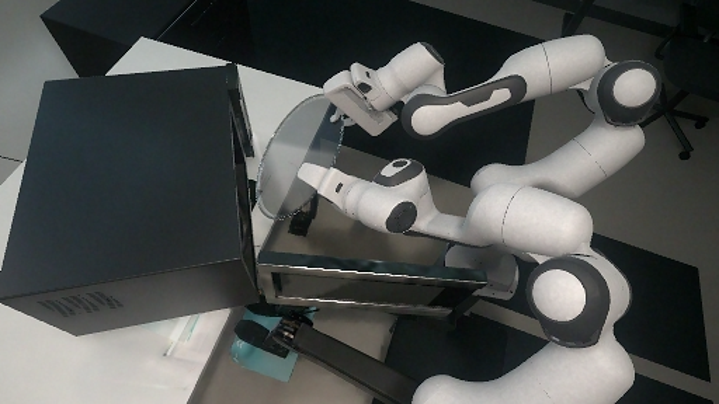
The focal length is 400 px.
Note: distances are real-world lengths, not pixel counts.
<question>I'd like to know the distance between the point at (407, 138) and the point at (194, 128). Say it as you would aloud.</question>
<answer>one hundred sixty-four centimetres</answer>
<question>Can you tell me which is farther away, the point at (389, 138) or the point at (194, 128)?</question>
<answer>the point at (389, 138)</answer>
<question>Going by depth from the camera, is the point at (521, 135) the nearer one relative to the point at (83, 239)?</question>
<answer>no</answer>
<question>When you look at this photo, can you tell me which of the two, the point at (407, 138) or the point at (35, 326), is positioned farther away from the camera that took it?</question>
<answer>the point at (407, 138)</answer>
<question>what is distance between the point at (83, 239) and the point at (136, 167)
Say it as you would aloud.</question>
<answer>nineteen centimetres</answer>
